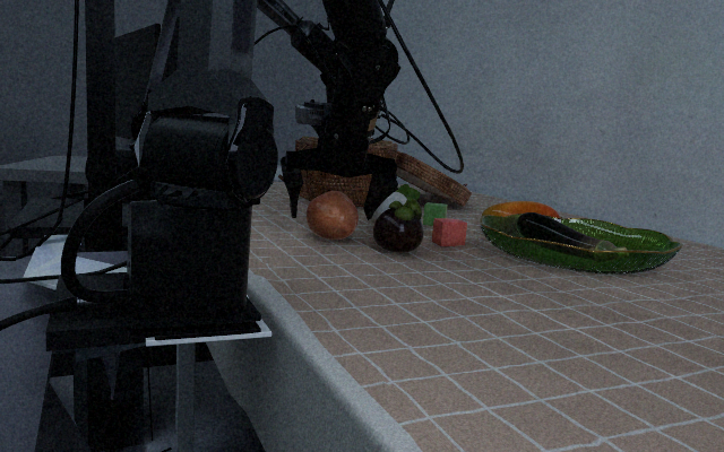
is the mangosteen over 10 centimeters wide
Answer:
no
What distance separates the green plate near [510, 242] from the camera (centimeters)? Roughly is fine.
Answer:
69
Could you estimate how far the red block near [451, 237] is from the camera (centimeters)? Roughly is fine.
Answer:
79
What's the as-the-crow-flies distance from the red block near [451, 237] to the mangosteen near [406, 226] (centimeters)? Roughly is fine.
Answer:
11
